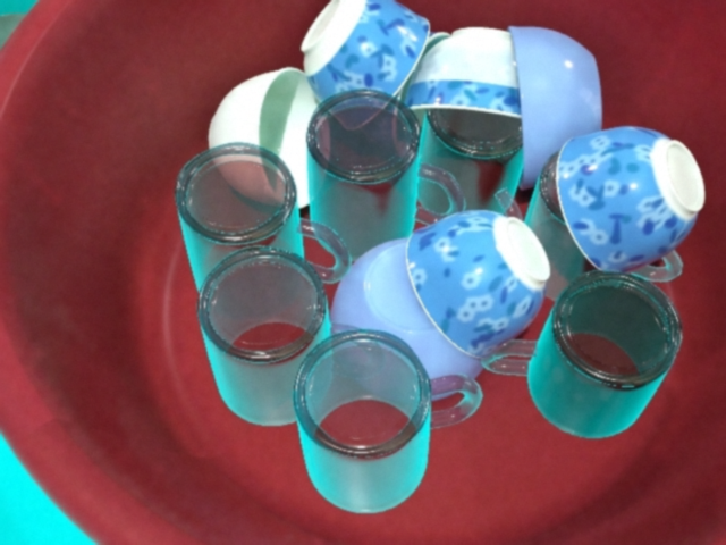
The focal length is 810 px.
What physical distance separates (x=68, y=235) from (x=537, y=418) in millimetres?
262

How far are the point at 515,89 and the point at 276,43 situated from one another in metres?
0.155

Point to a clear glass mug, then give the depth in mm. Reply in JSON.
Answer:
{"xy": [352, 449], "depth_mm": 346}

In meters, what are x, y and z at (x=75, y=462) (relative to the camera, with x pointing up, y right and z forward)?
(-0.066, -0.099, 0.281)

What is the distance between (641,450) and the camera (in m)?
0.429

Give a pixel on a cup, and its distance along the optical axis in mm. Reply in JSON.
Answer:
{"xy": [624, 350], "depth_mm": 384}

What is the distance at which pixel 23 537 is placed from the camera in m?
0.418

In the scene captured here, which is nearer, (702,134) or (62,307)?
(62,307)

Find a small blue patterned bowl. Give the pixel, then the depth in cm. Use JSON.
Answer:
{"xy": [629, 175], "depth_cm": 40.0}

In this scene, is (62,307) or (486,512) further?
(486,512)

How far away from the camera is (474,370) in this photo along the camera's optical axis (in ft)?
1.463

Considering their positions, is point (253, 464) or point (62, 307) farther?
point (253, 464)

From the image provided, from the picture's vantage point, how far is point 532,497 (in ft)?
1.386

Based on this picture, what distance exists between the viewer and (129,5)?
426 mm

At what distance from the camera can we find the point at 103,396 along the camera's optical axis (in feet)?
1.171

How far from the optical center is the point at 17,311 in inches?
12.85

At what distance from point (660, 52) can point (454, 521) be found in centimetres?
28.4

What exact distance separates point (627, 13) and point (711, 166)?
100 millimetres

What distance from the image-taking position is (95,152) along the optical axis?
0.426m

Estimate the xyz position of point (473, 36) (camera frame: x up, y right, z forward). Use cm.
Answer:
(13.2, 6.2, 45.8)
